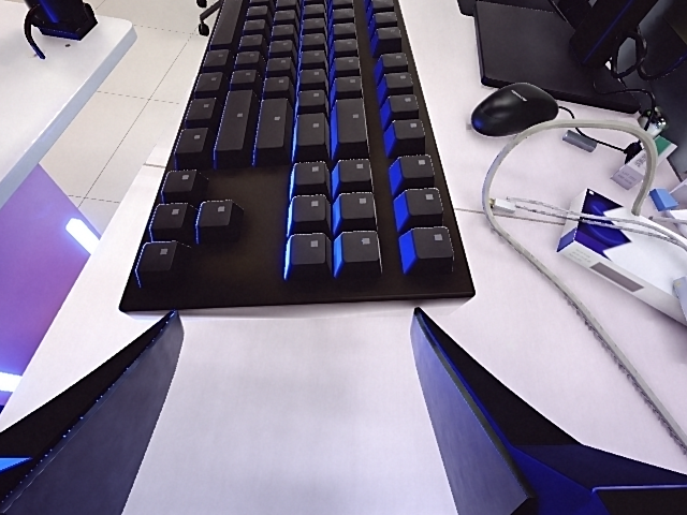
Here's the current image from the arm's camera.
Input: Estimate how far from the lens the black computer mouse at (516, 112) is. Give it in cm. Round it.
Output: about 35 cm
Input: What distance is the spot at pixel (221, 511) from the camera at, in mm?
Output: about 177 mm
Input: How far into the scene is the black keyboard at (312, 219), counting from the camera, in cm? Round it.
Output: about 12 cm
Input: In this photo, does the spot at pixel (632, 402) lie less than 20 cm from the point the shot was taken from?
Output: no
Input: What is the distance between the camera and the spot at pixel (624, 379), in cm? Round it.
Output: about 25 cm
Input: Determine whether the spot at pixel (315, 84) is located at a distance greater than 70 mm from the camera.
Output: yes
